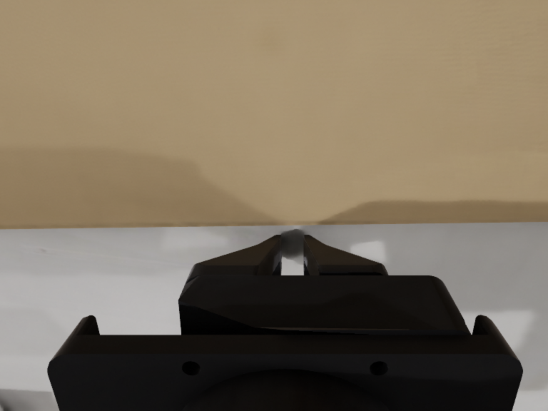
| distance from camera to pixel (x=350, y=188) (inches) | 7 |
| distance from camera to pixel (x=394, y=273) (inches) | 8 |
| distance from camera to pixel (x=386, y=150) (inches) | 6 |
| distance from camera to pixel (x=212, y=178) (inches) | 7 |
| distance from camera to pixel (x=170, y=66) (inches) | 5 |
